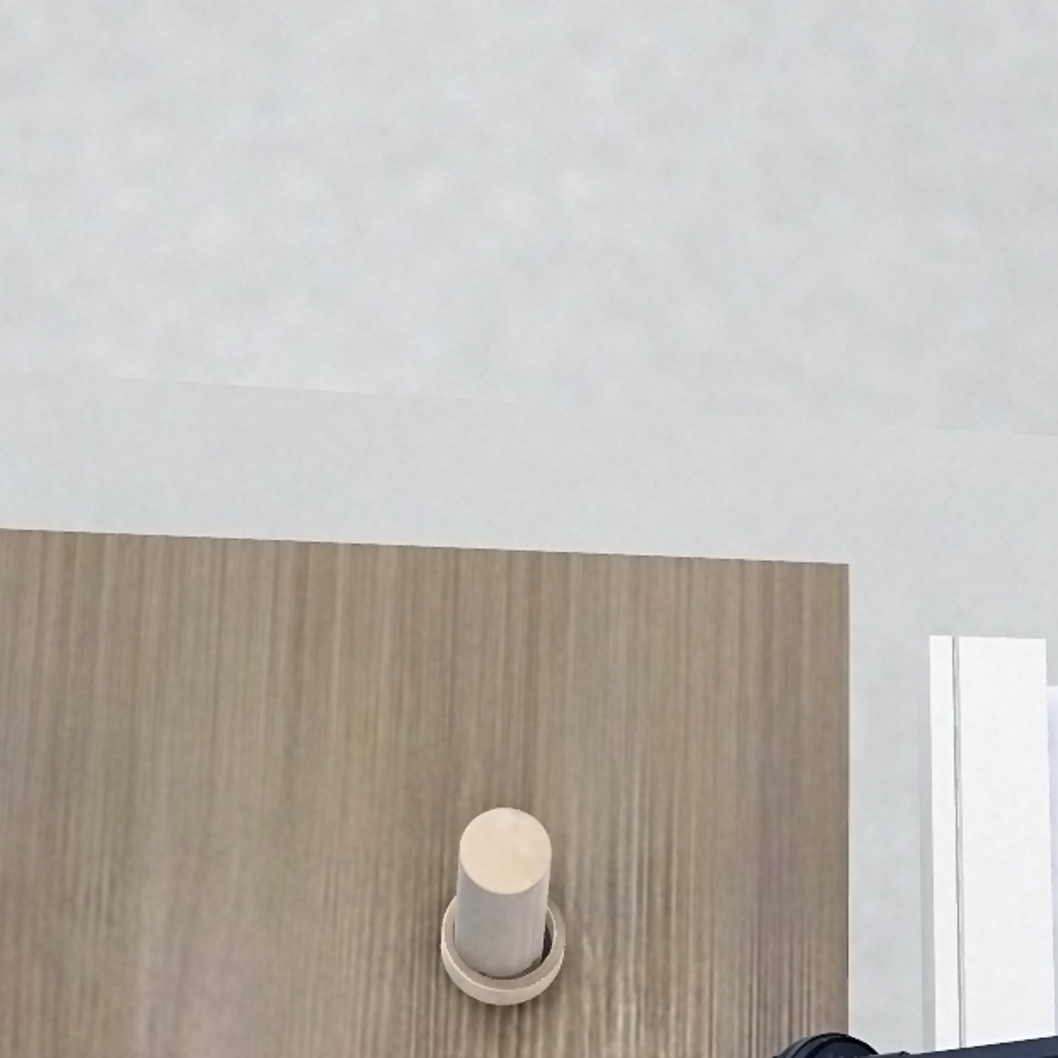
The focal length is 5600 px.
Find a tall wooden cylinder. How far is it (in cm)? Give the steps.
Location: (501, 908)
Edges: (456, 891), (546, 895)
Size in the image = √((546 - 456)² + (895 - 891)²) = 90 px
Physical size ≈ 2.9 cm
Depth = focal length × physical size / size in the image = 5600 × 2.9 / 90 = 180.4 cm
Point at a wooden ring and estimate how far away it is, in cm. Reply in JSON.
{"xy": [472, 989], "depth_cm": 185.2}
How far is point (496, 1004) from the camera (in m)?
1.858
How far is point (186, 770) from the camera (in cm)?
189.2
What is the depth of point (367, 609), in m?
1.918
